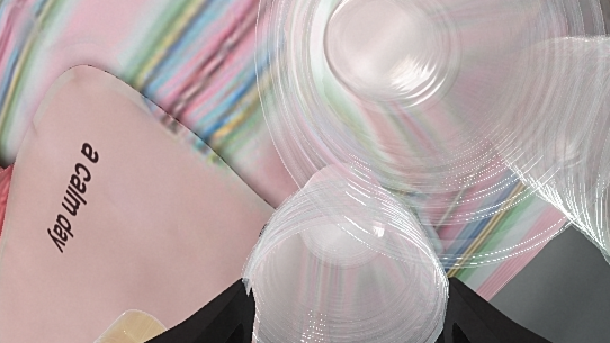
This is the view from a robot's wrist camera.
* **horizontal and vertical end effector correction for the clear plastic cups at (284, 309) (centimeters):** left 2.5; down 2.3
* **the point at (110, 281) vs the point at (207, 71) gripper proximity:** point at (207, 71)
* **the point at (98, 78) vertical offset from gripper line, tool frame (centimeters):** up 5.8
* **the clear plastic cups at (284, 309) ahead of fingertips along the gripper's pointing direction (centimeters):** 1.2
* **gripper lateral delta to the point at (98, 78) (centimeters):** left 15.9
* **fingertip plane to the point at (98, 78) (centimeters):** 10.3
